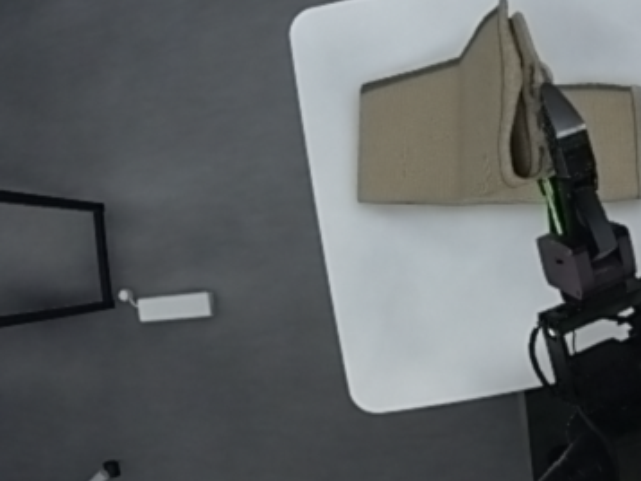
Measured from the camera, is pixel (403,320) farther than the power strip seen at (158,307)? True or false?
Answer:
false
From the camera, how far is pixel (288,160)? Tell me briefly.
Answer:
Roughly 1.7 m from the viewpoint.
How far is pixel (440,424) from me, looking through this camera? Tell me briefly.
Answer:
Around 1.6 m.
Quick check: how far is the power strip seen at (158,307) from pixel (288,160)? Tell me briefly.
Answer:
Roughly 0.6 m in a straight line.
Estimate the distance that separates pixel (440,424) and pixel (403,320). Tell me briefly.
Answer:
I get 0.9 m.
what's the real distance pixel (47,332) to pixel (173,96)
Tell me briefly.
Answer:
About 0.9 m.
